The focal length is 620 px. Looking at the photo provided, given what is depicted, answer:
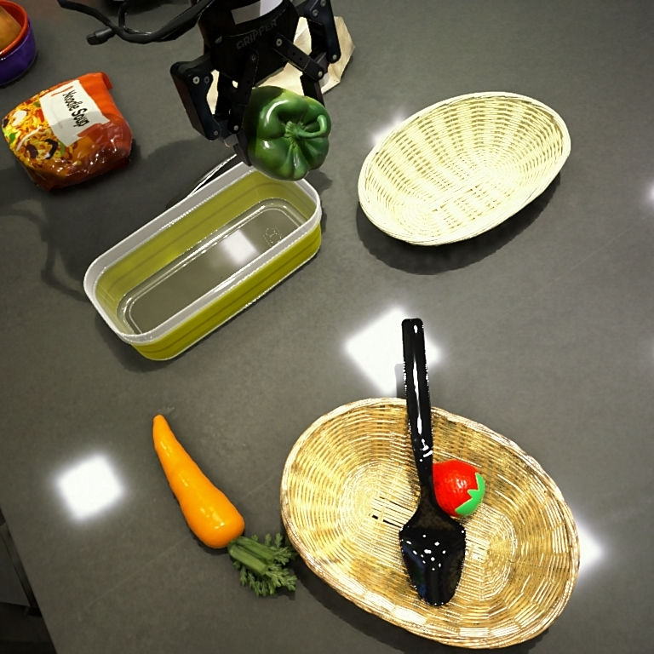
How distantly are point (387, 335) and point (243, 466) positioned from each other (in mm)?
182

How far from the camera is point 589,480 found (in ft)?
1.682

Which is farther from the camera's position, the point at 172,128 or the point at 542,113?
the point at 172,128

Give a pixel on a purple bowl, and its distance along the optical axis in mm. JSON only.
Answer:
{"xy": [9, 62], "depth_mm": 825}

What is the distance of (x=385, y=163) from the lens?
0.661m

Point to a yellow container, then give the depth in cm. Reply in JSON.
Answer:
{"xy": [191, 246], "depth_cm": 66.8}

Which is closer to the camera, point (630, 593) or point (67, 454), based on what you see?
point (630, 593)

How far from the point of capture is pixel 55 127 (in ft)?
2.447

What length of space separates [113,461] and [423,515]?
0.286 metres

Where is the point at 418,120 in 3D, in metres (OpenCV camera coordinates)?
(0.099, -0.223, 0.668)

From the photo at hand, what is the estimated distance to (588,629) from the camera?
461 millimetres

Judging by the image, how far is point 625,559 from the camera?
48.1cm

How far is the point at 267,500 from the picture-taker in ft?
1.757

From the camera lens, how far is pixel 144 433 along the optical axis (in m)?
0.579

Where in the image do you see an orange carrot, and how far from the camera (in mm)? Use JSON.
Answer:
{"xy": [192, 484], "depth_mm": 517}

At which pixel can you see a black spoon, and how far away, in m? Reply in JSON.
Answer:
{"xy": [421, 537], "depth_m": 0.493}

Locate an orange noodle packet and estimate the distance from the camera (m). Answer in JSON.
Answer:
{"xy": [82, 121], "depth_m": 0.745}

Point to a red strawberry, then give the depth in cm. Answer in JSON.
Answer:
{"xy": [463, 478], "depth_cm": 47.9}

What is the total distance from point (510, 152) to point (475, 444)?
35.3 centimetres

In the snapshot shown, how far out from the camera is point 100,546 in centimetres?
53.3

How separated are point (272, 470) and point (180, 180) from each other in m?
0.372

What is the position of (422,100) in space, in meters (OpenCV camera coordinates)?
(0.116, -0.274, 0.748)

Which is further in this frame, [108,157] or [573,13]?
[573,13]
